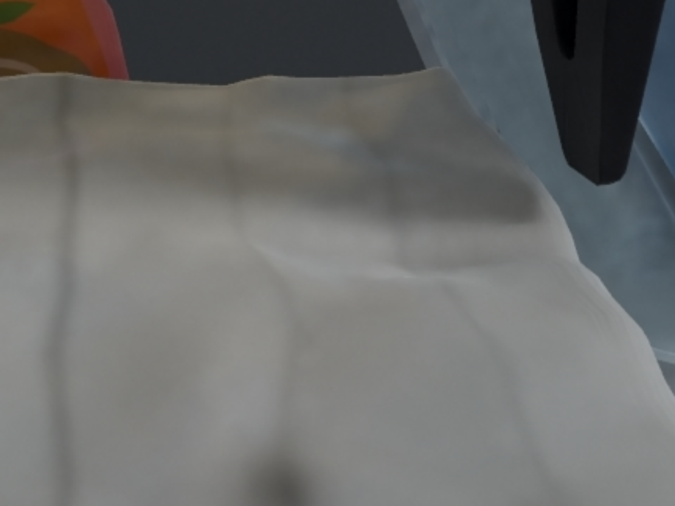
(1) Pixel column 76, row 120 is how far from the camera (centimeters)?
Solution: 18.1
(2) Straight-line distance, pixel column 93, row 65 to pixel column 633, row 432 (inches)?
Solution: 5.8
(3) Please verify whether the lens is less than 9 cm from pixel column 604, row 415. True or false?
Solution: False.
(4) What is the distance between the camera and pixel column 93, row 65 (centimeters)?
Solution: 23.1
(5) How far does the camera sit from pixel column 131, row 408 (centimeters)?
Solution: 11.6
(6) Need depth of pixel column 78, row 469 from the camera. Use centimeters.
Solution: 10.6
